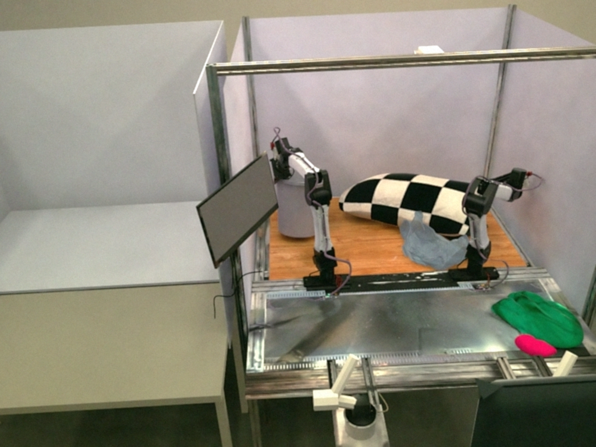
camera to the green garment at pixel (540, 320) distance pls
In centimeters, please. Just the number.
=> 200
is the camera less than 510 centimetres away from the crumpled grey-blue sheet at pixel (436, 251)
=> Yes
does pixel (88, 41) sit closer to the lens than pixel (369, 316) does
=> No
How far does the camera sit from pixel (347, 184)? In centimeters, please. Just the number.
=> 295
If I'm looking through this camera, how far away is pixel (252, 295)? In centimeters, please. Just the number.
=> 224
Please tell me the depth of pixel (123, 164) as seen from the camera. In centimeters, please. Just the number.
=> 285
